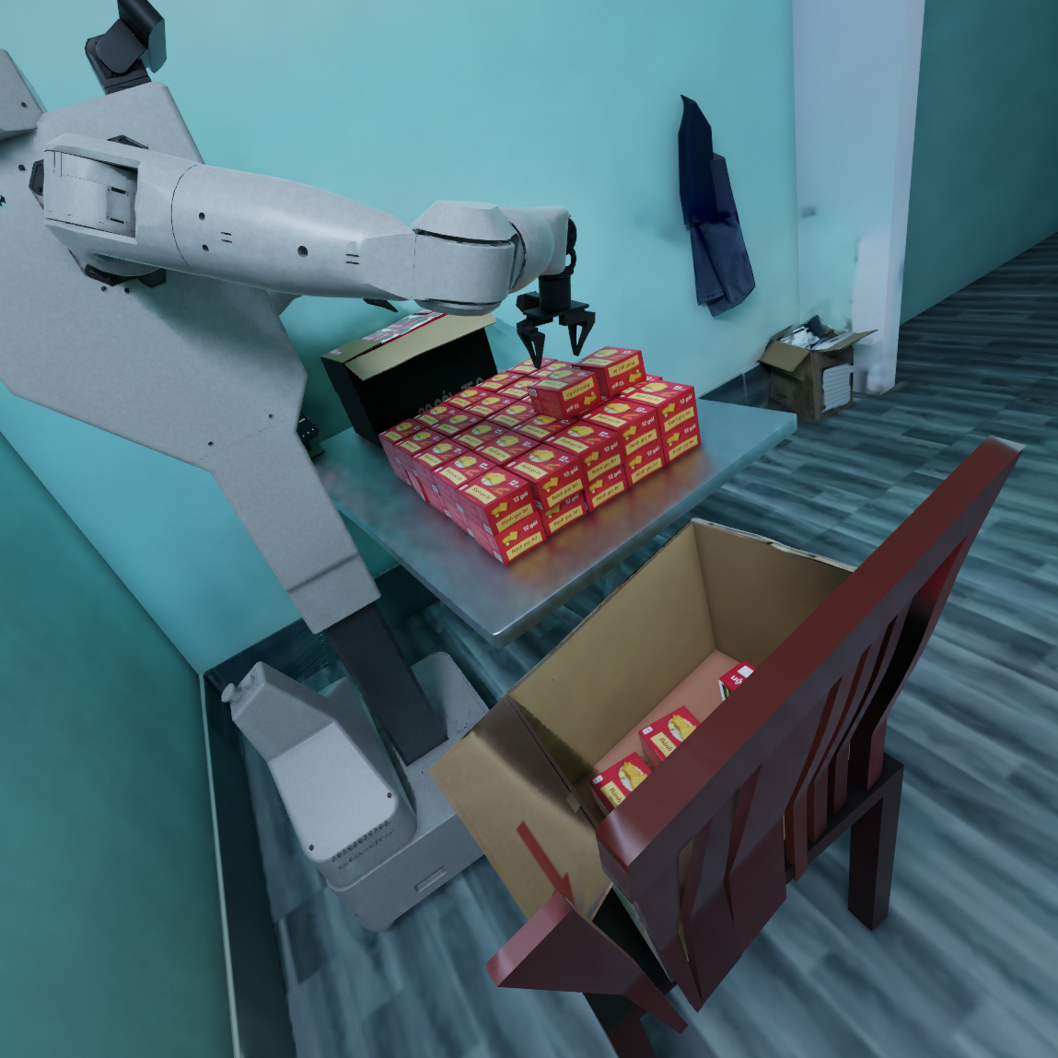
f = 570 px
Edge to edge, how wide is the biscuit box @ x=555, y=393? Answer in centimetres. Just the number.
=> 14.6
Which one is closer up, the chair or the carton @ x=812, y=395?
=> chair
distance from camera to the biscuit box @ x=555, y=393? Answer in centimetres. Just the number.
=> 106.8
